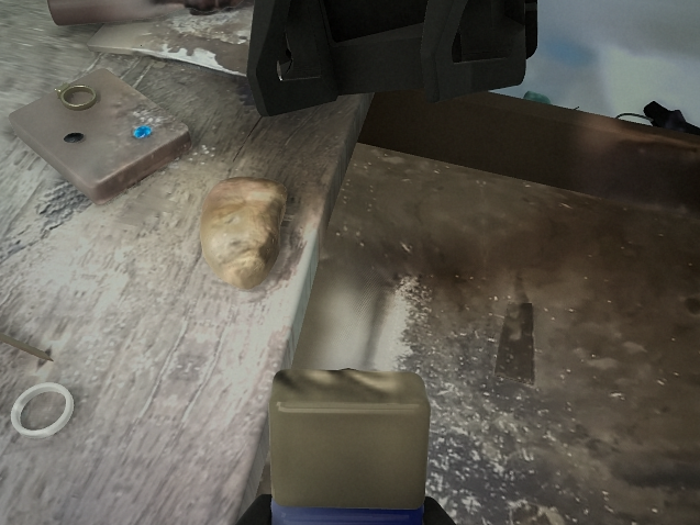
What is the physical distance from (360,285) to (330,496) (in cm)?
31.1

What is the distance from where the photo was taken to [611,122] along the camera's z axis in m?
0.438

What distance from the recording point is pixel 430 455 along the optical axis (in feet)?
1.078

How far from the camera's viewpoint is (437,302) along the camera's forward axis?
39.5 cm

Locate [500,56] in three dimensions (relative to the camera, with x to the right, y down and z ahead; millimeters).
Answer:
(52, -71, 212)

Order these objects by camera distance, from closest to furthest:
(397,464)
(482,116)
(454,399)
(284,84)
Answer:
(397,464) → (284,84) → (454,399) → (482,116)

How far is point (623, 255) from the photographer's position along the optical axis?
43.3cm

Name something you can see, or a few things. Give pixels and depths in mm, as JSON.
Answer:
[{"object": "dark flat strip", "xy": [519, 317], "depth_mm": 388}, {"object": "white ring", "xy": [17, 405], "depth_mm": 228}, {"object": "square block", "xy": [85, 159], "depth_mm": 299}]

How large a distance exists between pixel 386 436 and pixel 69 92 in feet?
1.009

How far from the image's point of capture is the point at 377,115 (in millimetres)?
474

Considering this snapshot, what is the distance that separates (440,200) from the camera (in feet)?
1.499

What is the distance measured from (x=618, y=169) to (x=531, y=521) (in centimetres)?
26.5

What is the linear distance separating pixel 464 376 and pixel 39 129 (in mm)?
266

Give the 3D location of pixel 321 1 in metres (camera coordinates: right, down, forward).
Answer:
(-0.011, -0.099, 0.234)

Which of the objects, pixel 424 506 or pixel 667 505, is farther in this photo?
pixel 667 505

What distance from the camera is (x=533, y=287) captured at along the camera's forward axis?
0.409m

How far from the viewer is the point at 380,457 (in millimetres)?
88
